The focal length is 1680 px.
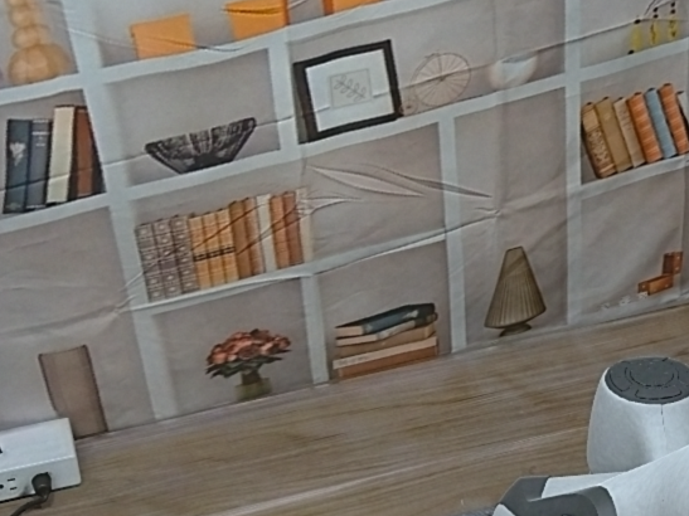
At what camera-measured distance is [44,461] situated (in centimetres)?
186.1

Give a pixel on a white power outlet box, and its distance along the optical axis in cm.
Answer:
[9, 468], 185.5 cm

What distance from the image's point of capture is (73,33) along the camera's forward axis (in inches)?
63.83

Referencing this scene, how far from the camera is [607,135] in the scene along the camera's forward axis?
191.1 centimetres

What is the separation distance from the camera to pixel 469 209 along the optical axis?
190.2 centimetres

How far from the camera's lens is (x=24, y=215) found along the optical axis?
1.718 metres

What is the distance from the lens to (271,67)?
1713 millimetres

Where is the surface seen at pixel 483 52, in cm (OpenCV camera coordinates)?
(14.8, -22.0, 179.0)

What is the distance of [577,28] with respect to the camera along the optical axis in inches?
71.38

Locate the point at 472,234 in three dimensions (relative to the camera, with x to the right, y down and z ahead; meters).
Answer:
(0.148, -0.027, 1.925)

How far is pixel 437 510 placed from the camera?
1.829 meters
